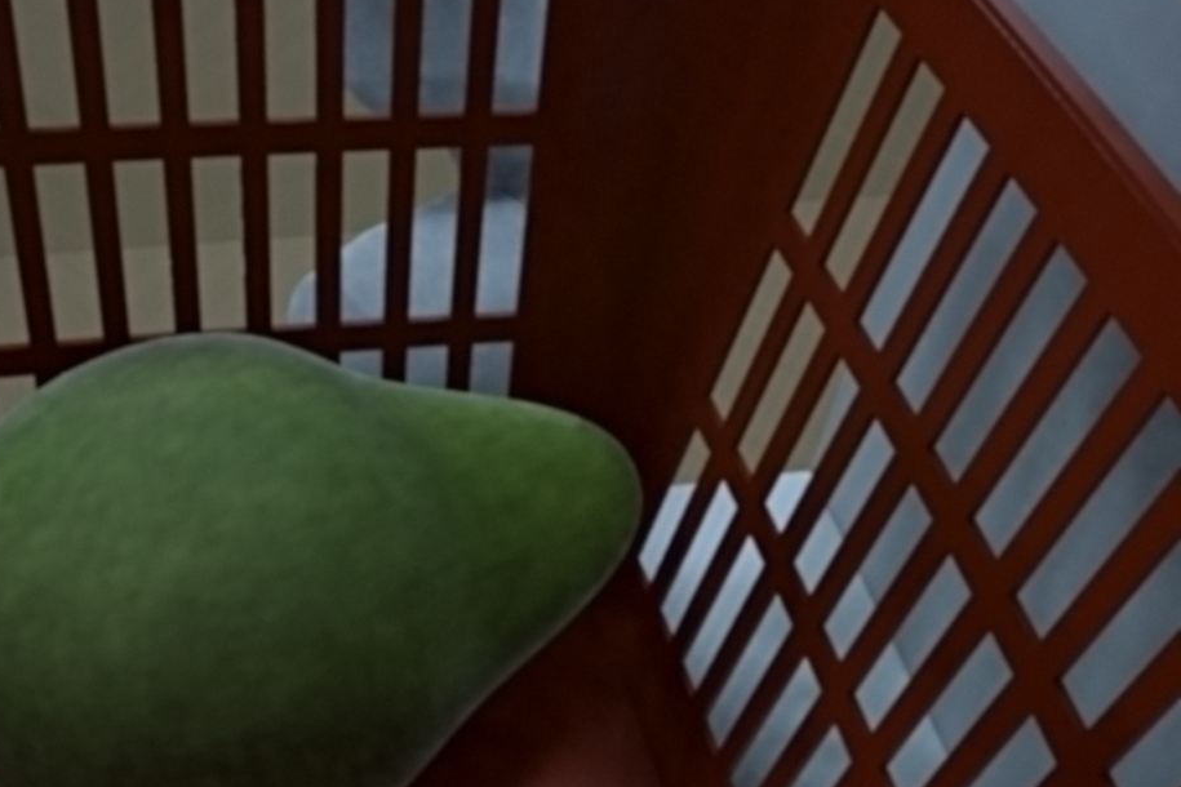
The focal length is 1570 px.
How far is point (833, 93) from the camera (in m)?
0.18
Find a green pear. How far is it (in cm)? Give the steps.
Location: (257, 519)
Edges: (60, 376), (437, 750)
Size in pixels = sqrt((437 - 60)^2 + (750 - 376)^2) = 531 px
Physical size: about 5.9 cm
Distance = focal length * physical size / size in pixels = 1570 * 5.9 / 531 = 17.4 cm
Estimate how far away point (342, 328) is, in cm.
21.4
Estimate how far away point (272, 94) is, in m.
1.51
